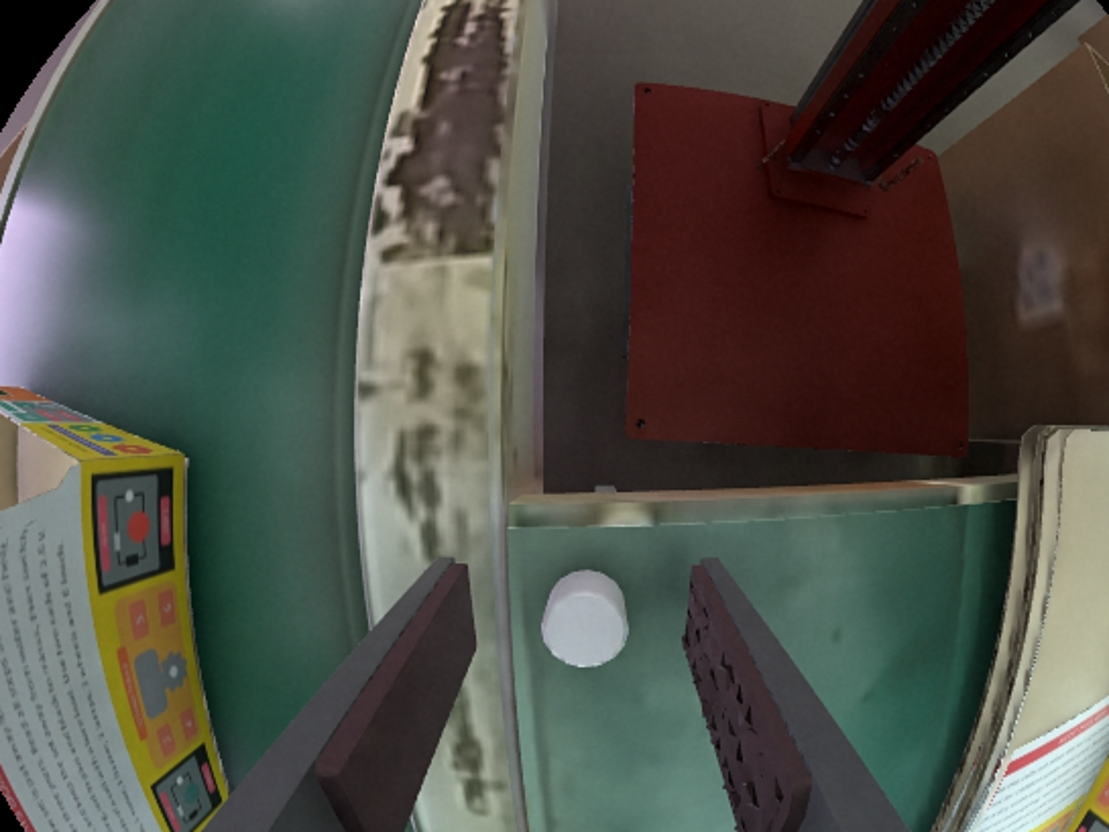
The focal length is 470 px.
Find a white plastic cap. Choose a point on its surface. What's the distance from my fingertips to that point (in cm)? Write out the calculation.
Where the fingertips would meet: at (577, 609), depth ≈ 8.7 cm
White plastic cap: at (582, 619), depth ≈ 8.6 cm
Ahead = object depth − fingertip depth = 8.6 − 8.7 = -0.1 cm
Right of the fingertips ≈ 0.1 cm
Down from the fingertips ≈ 0.1 cm
Total distance = √(ahead² + right² + down²) = √((-0.1)² + 0.1² + 0.1²) = 0.2 cm
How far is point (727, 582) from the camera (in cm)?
7.5
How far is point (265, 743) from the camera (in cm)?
11.6
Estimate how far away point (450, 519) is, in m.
0.102
